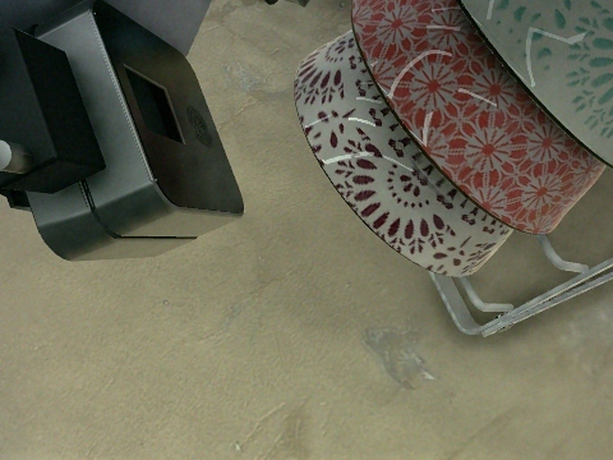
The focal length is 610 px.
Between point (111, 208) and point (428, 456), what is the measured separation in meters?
0.220

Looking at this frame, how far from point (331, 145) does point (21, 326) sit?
0.206 metres

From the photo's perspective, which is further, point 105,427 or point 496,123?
point 105,427

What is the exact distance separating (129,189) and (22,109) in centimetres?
2.0

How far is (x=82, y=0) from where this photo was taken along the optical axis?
4.32 inches

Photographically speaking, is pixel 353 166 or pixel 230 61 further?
pixel 230 61

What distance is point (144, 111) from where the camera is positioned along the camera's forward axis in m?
0.137

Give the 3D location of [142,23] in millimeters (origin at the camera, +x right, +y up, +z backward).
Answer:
(-33, 42, -125)

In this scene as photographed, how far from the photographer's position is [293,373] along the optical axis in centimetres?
29.4

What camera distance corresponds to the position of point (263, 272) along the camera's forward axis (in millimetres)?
311

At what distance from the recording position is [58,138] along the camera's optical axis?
90 mm

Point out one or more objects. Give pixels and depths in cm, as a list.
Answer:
- white wire dish rack (461, 309): 28.5 cm

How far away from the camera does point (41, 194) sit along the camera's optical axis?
0.342 feet

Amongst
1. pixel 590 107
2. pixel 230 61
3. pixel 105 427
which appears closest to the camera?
pixel 590 107

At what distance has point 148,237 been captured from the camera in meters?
0.117

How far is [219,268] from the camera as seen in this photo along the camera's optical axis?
315 millimetres

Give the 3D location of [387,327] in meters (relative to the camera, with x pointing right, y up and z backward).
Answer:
(0.039, -0.047, -0.294)
